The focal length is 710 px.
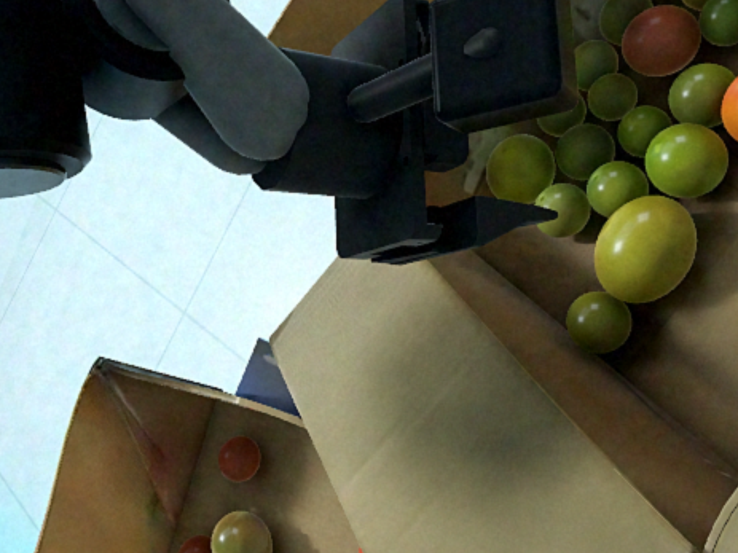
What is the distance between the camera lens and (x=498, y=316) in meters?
0.422

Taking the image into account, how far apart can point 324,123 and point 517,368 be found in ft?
0.575

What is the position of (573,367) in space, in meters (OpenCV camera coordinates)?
(0.115, 0.051, 0.405)

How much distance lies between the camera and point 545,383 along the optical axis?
1.187ft

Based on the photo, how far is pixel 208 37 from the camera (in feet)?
0.752

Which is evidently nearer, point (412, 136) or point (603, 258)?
point (412, 136)

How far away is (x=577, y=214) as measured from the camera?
46.6 cm

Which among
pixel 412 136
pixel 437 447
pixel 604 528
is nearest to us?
pixel 412 136

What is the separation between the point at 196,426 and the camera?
0.712m

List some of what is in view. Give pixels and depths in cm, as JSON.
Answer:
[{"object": "small green tomato", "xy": [592, 313], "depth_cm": 42.4}, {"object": "brownish red tomato", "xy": [678, 29], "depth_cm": 43.9}]

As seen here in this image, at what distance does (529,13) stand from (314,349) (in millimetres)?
326

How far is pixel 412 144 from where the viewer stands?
273mm

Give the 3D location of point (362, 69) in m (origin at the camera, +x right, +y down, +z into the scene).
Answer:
(-0.002, -0.083, 0.278)

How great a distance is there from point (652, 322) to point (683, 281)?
3.0cm

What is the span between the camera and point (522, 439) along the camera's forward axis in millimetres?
347

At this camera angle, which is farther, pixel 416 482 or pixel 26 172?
pixel 416 482

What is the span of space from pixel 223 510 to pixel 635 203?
0.485 m

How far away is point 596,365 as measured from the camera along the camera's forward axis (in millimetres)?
430
